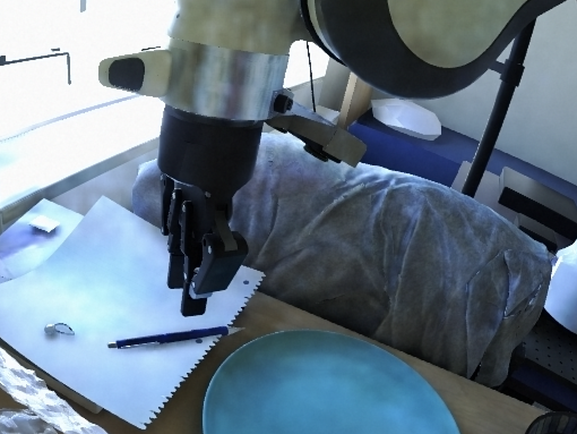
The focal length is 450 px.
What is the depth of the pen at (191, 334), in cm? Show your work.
True span ≈ 14.4 cm
Edge pixels: (107, 346), (244, 328)
Apparent span = √((244 − 107)² + (346 − 328)²) = 138 px
Distance = focal length × true span ÷ apparent span = 450 × 14.4 ÷ 138 = 47.0 cm
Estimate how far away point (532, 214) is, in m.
1.126
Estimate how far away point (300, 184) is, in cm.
54.1
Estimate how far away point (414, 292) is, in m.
0.525
